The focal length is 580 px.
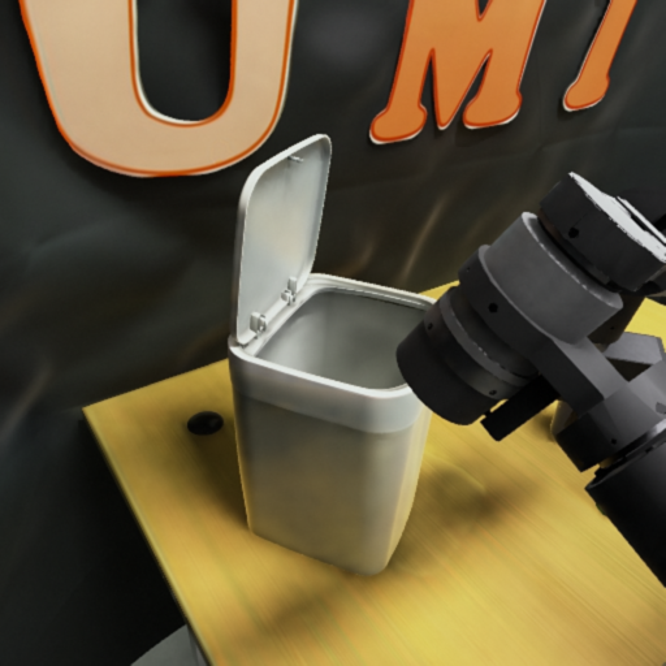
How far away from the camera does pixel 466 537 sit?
2.556 ft

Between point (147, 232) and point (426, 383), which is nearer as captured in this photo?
point (426, 383)

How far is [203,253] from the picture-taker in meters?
0.91

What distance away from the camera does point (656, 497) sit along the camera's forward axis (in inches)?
9.96

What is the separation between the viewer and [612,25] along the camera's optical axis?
1145 millimetres

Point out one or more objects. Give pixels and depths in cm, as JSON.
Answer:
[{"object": "white garbage bin", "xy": [290, 350], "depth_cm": 81.1}]

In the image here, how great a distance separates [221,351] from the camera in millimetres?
1134

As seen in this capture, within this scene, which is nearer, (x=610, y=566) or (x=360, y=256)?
(x=610, y=566)

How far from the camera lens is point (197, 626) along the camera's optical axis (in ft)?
2.18

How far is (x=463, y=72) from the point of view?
0.94 m

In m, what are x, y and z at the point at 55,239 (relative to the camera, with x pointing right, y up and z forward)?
(-0.346, 0.116, 0.725)

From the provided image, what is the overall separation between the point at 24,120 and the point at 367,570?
66.5 centimetres

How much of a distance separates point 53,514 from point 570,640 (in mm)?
869

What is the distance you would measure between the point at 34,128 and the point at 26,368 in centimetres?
33.5

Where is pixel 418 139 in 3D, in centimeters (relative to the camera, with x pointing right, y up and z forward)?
(14.4, 32.6, 98.2)

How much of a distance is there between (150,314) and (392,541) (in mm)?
520

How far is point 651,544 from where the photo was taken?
0.854 ft

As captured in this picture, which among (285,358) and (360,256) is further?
(360,256)
